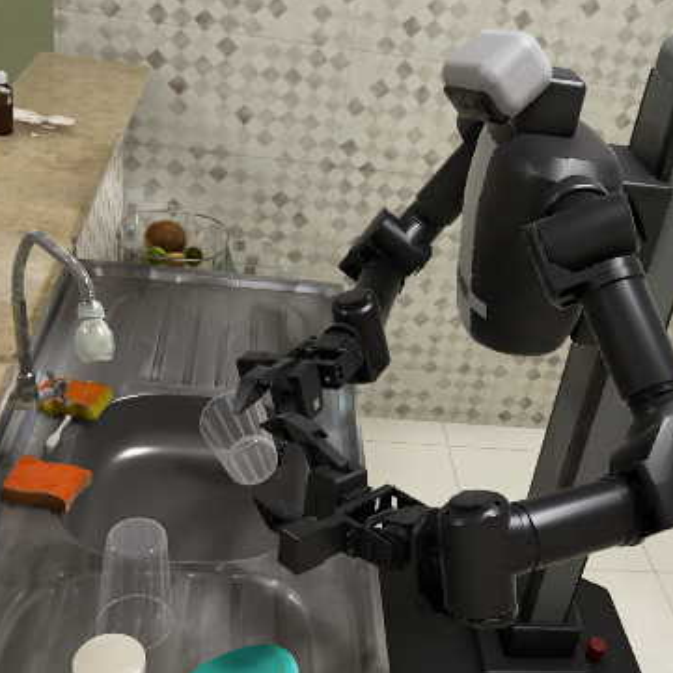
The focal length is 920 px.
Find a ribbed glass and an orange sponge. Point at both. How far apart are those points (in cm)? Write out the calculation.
Ribbed glass: at (248, 459), depth: about 113.1 cm
Orange sponge: at (17, 489), depth: about 121.6 cm
Offset in the image plane: about 32.7 cm
Depth offset = 121.6 - 113.1 = 8.5 cm
Distance = sqrt(offset in the image plane^2 + depth offset^2) = sqrt(32.7^2 + 8.5^2) = 33.8 cm
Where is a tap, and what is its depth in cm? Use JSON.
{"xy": [90, 349], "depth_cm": 95.4}
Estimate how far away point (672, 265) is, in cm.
141.0
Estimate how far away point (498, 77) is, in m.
1.23
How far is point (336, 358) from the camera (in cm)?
137.7
